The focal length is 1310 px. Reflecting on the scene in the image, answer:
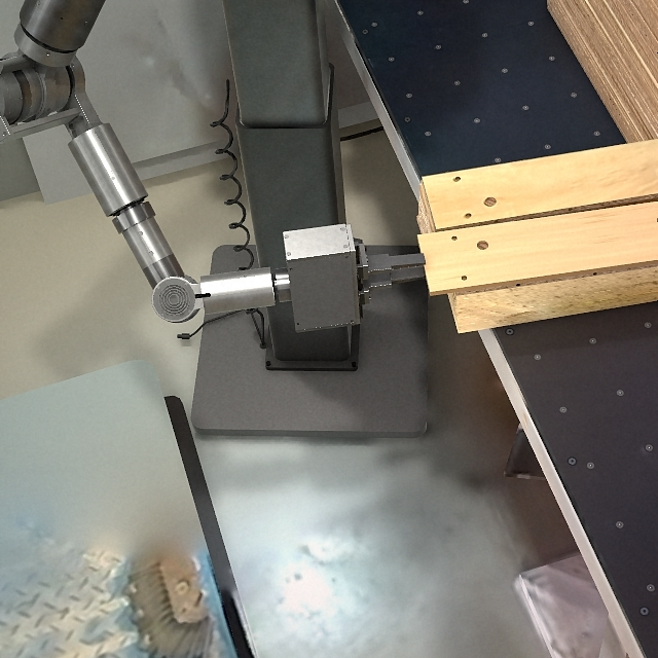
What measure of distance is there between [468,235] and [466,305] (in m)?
0.089

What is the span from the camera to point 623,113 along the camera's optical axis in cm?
184.0

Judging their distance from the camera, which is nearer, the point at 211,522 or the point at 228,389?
the point at 211,522

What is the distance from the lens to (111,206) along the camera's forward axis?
162.7 cm

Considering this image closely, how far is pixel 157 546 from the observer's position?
2.383 metres

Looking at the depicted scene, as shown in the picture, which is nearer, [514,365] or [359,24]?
[514,365]

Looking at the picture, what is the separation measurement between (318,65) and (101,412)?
866mm

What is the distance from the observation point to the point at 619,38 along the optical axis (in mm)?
1796

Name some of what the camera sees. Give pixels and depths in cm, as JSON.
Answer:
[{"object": "wood board", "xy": [459, 209], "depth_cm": 167.0}]

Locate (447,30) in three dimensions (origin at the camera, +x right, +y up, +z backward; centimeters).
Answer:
(18.2, 45.8, -201.2)

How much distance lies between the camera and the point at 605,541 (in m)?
1.499

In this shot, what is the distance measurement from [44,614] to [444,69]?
117.5cm

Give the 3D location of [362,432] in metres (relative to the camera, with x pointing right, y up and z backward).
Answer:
(0.068, -0.209, -2.652)

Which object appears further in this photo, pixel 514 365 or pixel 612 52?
pixel 612 52

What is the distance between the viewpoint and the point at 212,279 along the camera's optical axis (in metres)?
1.605

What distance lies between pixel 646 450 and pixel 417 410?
112.3cm

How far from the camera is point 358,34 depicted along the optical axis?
2019mm

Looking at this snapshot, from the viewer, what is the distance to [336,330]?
2646mm
